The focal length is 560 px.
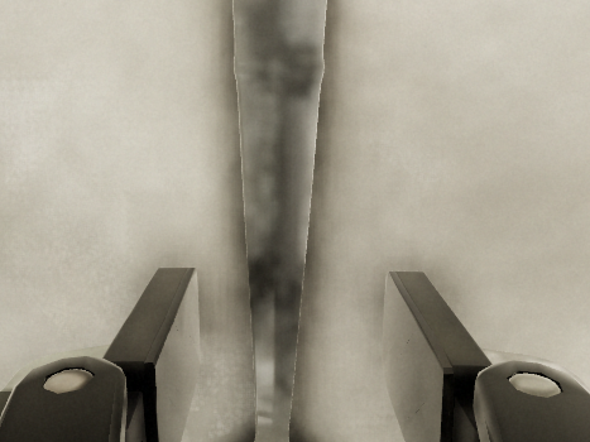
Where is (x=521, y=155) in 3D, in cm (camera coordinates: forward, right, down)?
(10.9, 4.3, -1.3)

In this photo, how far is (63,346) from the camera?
0.117 m

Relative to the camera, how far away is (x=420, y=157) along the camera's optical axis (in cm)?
10.9

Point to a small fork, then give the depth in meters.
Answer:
(286, 92), 0.099 meters

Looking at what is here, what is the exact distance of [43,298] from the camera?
0.376 ft

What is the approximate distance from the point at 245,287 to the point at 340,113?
0.040m

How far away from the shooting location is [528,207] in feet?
0.364

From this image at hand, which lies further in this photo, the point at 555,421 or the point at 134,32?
the point at 134,32

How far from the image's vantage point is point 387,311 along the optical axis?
103 mm

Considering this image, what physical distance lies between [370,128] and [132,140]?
47mm

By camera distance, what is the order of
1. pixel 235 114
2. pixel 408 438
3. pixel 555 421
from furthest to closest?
pixel 235 114 > pixel 408 438 > pixel 555 421

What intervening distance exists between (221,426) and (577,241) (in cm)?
8.2

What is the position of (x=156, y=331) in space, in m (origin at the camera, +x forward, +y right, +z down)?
(0.076, -0.019, 0.015)

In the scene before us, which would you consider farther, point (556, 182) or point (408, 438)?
point (556, 182)

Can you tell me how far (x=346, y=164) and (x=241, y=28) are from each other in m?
0.032

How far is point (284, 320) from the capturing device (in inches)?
4.09

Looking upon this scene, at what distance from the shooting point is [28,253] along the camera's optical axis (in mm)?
113

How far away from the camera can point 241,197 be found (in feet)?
0.363
